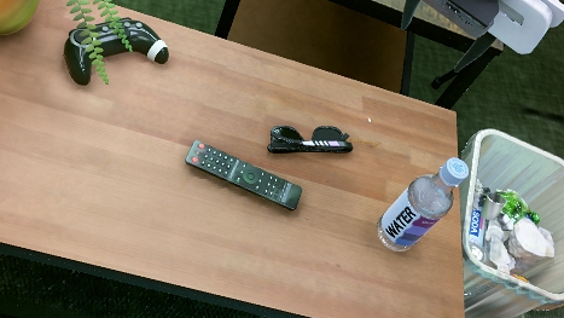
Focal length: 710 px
(1) Checking: how far is the crumpled green trash at pixel <513, 203> from my camera right now?
Solution: 143.4 cm
(2) Give an estimate of the distance between the dark grey remote control at pixel <284, 196> and point <21, 33>.
Solution: 47.2 cm
(3) Okay, the bottle at pixel <439, 197> versus the crumpled tissue at pixel <496, 248>: which one's closer to the camera?
Solution: the bottle
(4) Which is the more faraway one, the crumpled white paper at pixel <538, 248> or the black sunglasses at pixel <338, 142>?
Solution: the crumpled white paper
